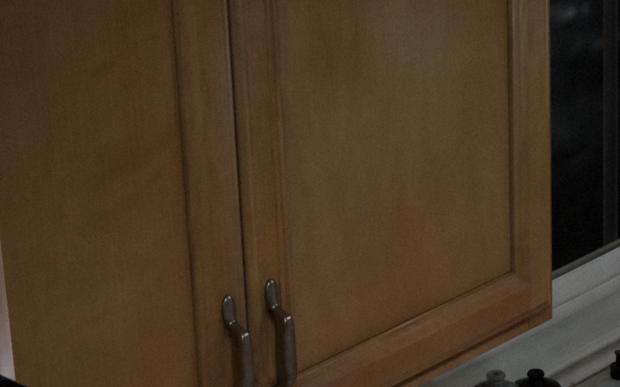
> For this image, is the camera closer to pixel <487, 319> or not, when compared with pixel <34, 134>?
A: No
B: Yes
A: No
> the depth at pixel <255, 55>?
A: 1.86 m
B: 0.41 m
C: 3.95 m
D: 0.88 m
A: 1.86 m
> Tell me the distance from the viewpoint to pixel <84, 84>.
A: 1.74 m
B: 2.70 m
A: 1.74 m
